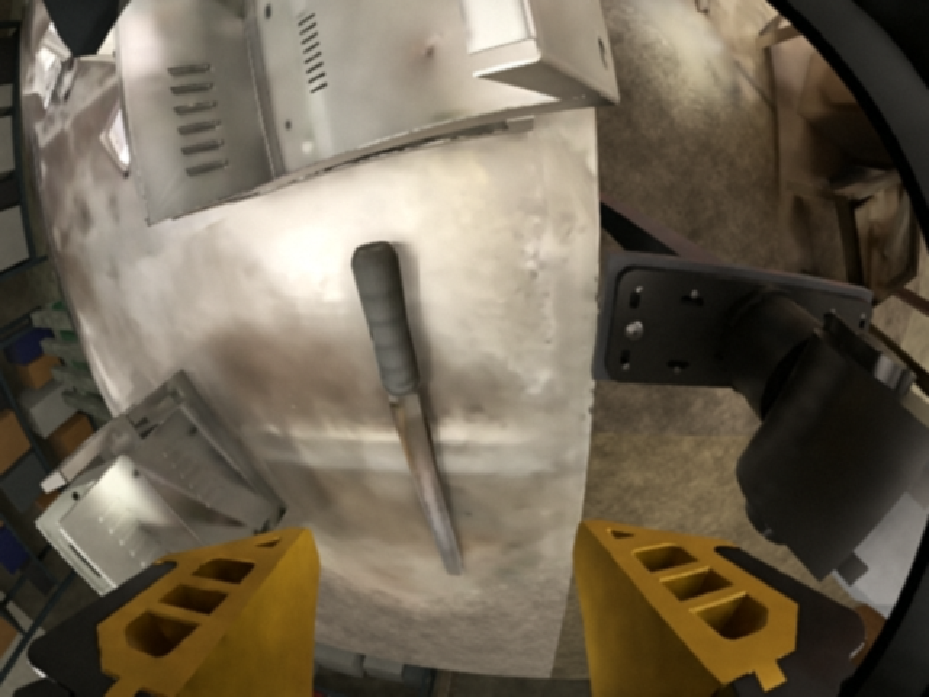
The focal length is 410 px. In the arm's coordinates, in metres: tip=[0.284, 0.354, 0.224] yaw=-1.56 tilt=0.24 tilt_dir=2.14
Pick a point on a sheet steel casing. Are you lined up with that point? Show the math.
Sheet steel casing: pixel (115, 517)
Going straight down, the gripper lands at: (505, 276)
Gap right in the picture ≈ -0.291 m
Gap up in the picture ≈ -0.146 m
Picture right, in the arm's axes = (cos(yaw), sin(yaw)) = (cos(-1.56), sin(-1.56)) = (0.011, -1.000)
Picture up, in the arm's axes = (-sin(yaw), cos(yaw)) = (1.000, 0.011)
Move = gap right * picture right + gap up * picture up = -0.291 * (0.011, -1.000) + (-0.146) * (1.000, 0.011) = (-0.149, 0.289) m
Target = tip + move = (0.284, 0.354) + (-0.149, 0.289) = (0.135, 0.643) m
Distance to move = sqrt((-0.149)^2 + 0.289^2) = 0.325 m
Lined up (within 0.02 m)? 0.325 >= 0.02, so no
